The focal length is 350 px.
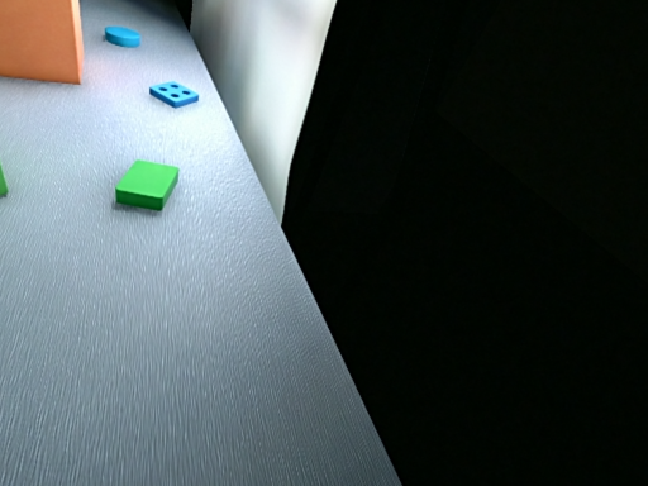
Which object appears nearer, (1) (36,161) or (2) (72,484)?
(2) (72,484)

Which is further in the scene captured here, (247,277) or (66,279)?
(247,277)

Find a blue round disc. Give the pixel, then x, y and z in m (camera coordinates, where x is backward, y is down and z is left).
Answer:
[127,39], at (-0.469, -0.304, 0.300)

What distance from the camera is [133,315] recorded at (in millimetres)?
192

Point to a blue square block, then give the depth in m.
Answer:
[172,95], 0.396 m

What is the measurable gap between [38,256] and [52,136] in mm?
151

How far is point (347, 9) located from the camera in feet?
0.80

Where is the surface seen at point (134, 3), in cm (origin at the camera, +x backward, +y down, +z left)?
(-65.8, -50.4, 40.4)

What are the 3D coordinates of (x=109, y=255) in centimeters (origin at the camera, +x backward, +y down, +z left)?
(-21.5, 0.8, 14.8)

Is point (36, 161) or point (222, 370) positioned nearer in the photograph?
point (222, 370)

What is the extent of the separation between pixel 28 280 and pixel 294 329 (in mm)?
165

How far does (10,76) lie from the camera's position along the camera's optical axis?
0.32m

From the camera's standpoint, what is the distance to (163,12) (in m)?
0.67

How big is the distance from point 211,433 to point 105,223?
16.4cm

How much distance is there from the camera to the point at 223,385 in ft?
0.61

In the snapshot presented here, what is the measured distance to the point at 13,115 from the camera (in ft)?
0.91

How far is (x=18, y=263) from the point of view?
18.6 centimetres

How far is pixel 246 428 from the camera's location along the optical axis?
17.6 cm

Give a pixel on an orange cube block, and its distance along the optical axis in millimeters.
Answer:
(41,20), 301 millimeters

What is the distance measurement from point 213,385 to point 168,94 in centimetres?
35.4
